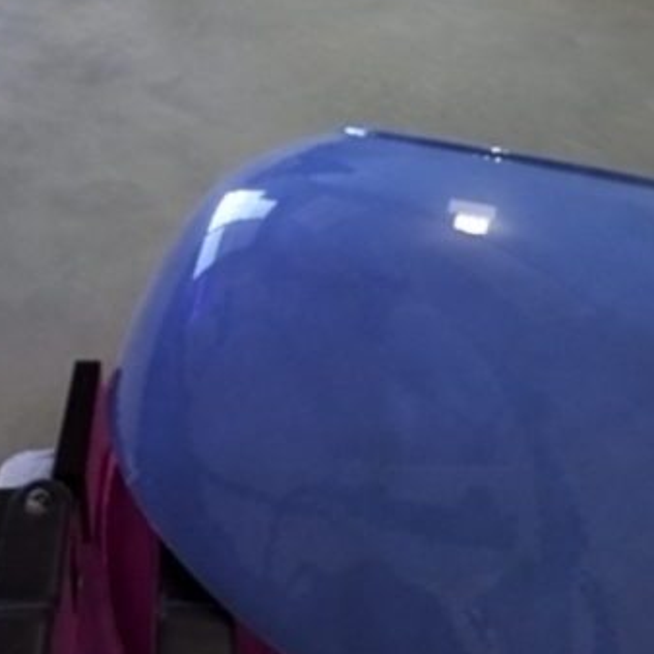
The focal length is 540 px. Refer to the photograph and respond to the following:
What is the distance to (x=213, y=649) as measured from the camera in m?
0.09

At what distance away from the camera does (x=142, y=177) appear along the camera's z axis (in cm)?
25.8

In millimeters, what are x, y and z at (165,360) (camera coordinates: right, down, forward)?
(-30, 6, 98)

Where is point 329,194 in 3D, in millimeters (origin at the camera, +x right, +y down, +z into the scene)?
(-1, -23, 93)

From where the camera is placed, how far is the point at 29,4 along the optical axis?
0.36 meters

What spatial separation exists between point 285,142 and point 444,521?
10.17 inches

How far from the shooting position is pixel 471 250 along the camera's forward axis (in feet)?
0.27

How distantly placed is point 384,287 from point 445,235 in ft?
0.04

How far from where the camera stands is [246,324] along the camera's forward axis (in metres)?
0.09

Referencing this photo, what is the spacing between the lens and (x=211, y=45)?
0.36 meters

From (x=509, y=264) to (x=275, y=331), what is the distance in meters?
0.03

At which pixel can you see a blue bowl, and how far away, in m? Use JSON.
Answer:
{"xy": [428, 341], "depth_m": 0.080}

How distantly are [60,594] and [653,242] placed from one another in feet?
0.33

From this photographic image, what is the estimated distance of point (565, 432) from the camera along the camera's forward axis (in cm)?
7.9

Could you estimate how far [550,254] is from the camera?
0.08m
